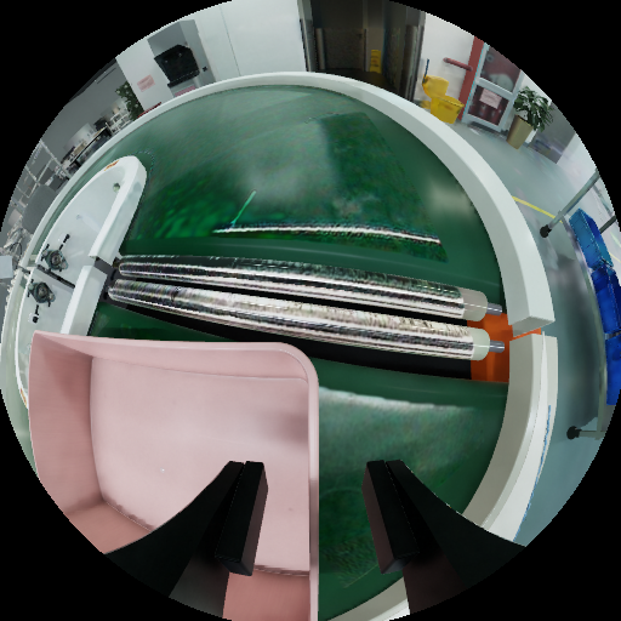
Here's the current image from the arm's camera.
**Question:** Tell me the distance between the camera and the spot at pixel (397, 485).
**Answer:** Approx. 55 millimetres.

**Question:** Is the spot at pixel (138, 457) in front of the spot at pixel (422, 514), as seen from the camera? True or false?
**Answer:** False.

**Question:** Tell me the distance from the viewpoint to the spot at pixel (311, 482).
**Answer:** Approx. 59 millimetres.

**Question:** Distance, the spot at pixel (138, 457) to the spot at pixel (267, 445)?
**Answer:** Approx. 154 millimetres.

